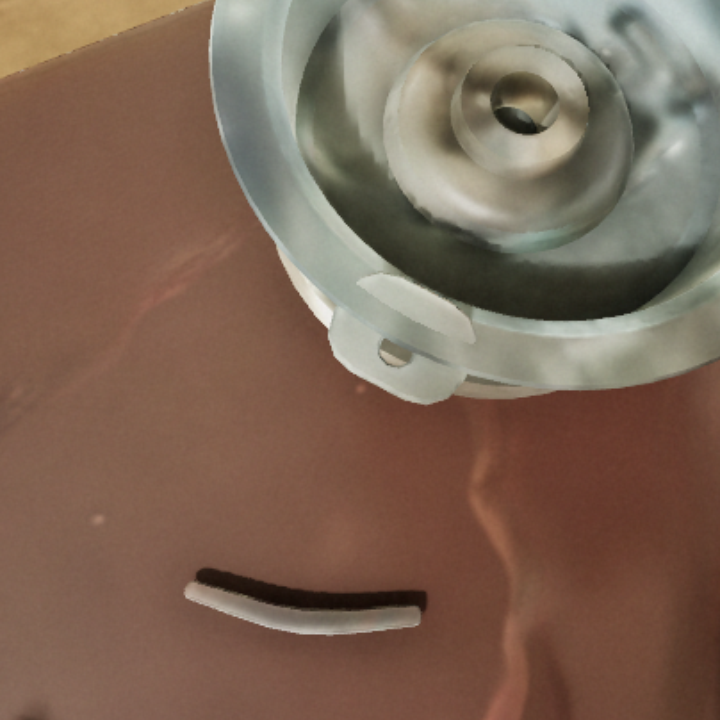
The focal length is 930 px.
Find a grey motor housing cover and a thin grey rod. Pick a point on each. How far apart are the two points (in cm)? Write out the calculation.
Grey motor housing cover: pixel (469, 175), depth ≈ 15.6 cm
Thin grey rod: pixel (255, 612), depth ≈ 16.7 cm
Gap across the image ≈ 8.6 cm
Depth gap = 16.7 − 15.6 = 1.1 cm
Distance = √(gap across the image² + depth gap²) = √(8.6² + 1.1²) = 8.7 cm
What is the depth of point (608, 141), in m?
0.160
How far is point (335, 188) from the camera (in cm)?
16.1
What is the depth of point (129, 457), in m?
0.179
